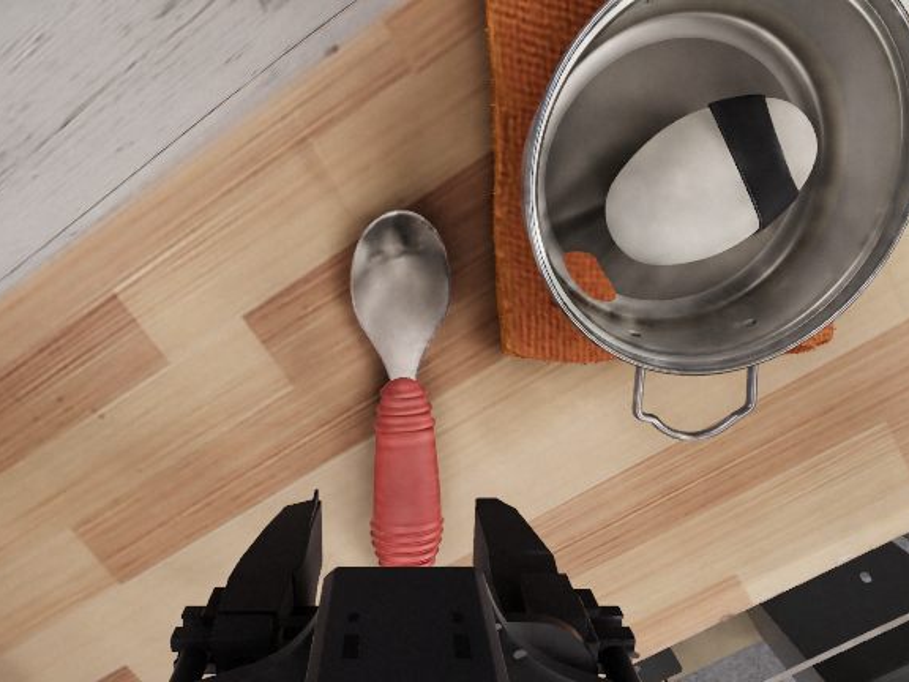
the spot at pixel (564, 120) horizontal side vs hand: right
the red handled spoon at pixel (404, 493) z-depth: 18.7 centimeters
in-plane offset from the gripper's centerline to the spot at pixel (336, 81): left by 2.0 centimeters; up by 12.8 centimeters
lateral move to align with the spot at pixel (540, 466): right by 5.1 centimeters
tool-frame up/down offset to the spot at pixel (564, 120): up by 11.6 centimeters
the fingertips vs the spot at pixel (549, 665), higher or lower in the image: higher
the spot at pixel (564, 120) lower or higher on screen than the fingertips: higher
